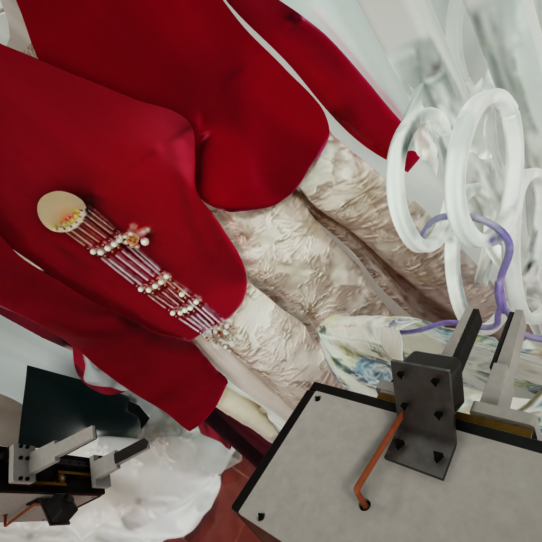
Operator: In three-dimensional space, how far apart are the spot at pixel [366, 389] and the purple hanger at [503, 306]? Round it.
Robot: 9 inches
Operator: Find the distance between the spot at pixel [231, 339] and the spot at pixel [192, 74]. Round it.
Robot: 14 inches
Operator: What's the distance from my viewpoint to the spot at pixel [192, 74]? Round it.
Robot: 19 inches
Operator: How far is the purple hanger at [503, 306] from where the picture was taken? Round it.
Robot: 11 inches
Operator: Camera distance of the spot at pixel [231, 339]? Round it.
Robot: 24 inches
Operator: Depth check: which is nearer the camera, the spot at pixel [428, 97] or the spot at pixel [366, 389]?
Robot: The spot at pixel [428, 97]
Operator: If you stretched a string from the spot at pixel [82, 204] straight to the spot at pixel [428, 97], how long would it be? Round it.
Robot: 14 inches
